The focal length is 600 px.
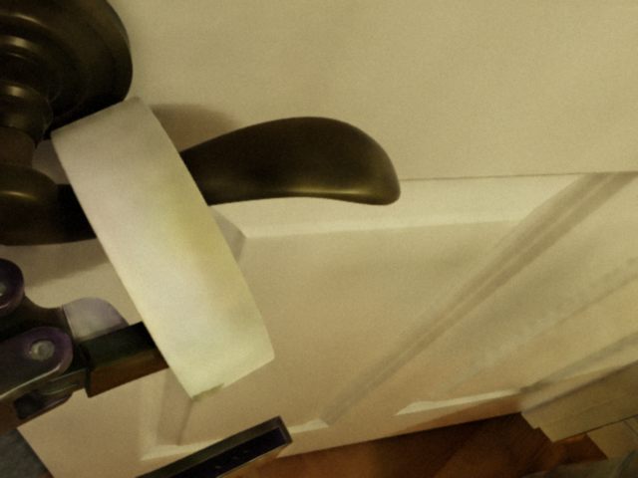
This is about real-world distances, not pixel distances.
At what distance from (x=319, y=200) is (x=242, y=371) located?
141 millimetres

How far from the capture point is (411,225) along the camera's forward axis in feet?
1.048

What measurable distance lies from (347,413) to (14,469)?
1.707ft

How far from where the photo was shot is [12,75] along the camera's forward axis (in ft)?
0.487

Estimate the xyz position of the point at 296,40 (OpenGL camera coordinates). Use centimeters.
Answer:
(-0.7, 6.0, -18.3)

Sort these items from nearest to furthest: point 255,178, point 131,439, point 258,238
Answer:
point 255,178
point 258,238
point 131,439

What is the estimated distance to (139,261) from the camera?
0.437 feet

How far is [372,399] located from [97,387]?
0.613m

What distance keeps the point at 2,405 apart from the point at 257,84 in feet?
0.392

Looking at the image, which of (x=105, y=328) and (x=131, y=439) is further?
(x=131, y=439)

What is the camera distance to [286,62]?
19.0 centimetres

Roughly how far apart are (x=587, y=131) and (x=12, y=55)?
23.0cm

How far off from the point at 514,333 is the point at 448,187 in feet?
1.047

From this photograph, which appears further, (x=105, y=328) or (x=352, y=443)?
(x=352, y=443)

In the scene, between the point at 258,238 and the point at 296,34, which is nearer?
the point at 296,34

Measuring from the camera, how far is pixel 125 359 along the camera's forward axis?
0.458 feet

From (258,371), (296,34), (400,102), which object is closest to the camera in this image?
(296,34)

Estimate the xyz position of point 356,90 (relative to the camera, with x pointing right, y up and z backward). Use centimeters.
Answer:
(1.3, 5.2, -21.0)

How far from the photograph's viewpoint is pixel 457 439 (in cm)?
111.2

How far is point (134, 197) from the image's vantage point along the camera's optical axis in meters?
0.135

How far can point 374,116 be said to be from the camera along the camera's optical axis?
22.5cm

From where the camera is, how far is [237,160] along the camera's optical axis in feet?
0.470

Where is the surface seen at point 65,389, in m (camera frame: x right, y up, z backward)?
(-0.061, -0.036, -0.144)
